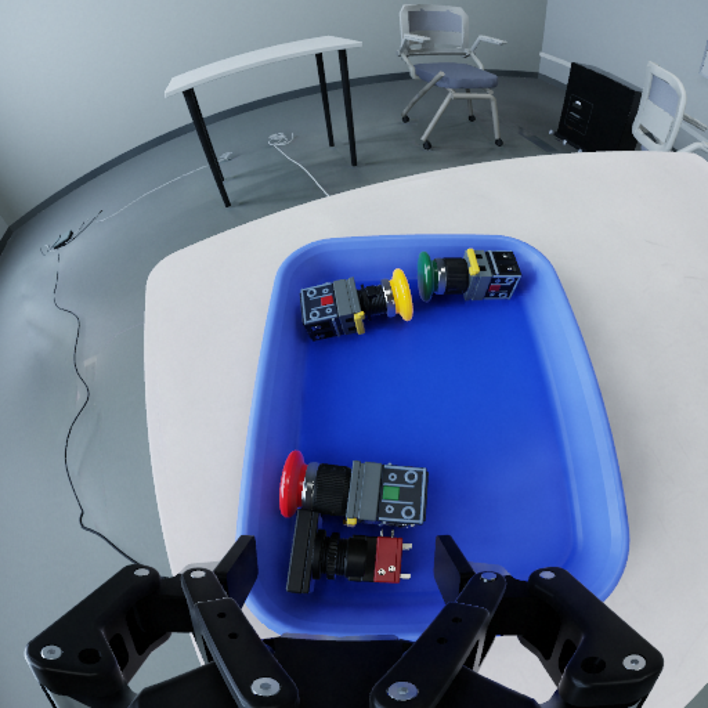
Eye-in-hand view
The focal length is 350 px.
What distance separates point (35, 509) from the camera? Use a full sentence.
The camera sees point (35, 509) at a depth of 88.4 cm.
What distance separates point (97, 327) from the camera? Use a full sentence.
The camera sees point (97, 327) at a depth of 133.7 cm.
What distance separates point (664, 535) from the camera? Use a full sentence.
The camera sees point (664, 535) at a depth of 15.6 cm.
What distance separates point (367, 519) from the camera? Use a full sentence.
The camera sees point (367, 519) at a depth of 16.6 cm.
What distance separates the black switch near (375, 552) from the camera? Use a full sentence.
The camera sees the black switch near (375, 552) at a depth of 16.5 cm.
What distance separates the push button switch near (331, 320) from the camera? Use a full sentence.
The camera sees the push button switch near (331, 320) at a depth of 24.0 cm.
